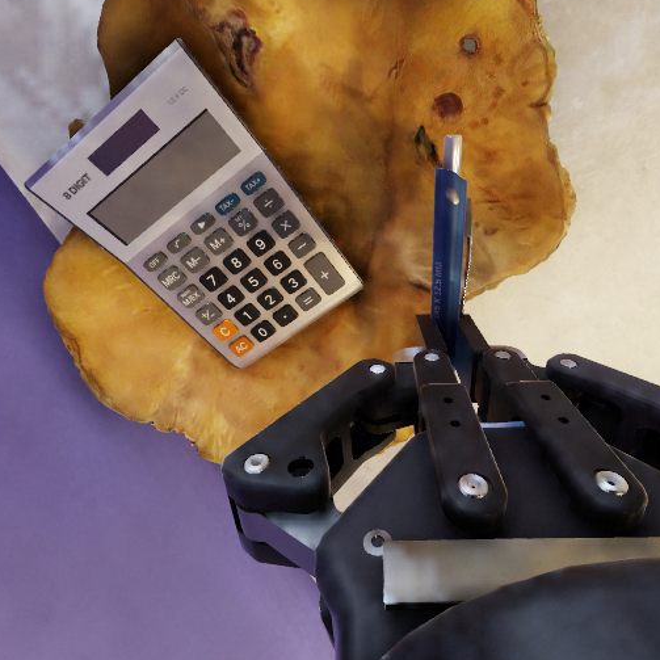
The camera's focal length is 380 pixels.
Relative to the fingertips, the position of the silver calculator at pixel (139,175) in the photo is higher.
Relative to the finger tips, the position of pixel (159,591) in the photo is lower.
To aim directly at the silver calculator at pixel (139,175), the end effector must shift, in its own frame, up.
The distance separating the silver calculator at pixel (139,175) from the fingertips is 17 centimetres.
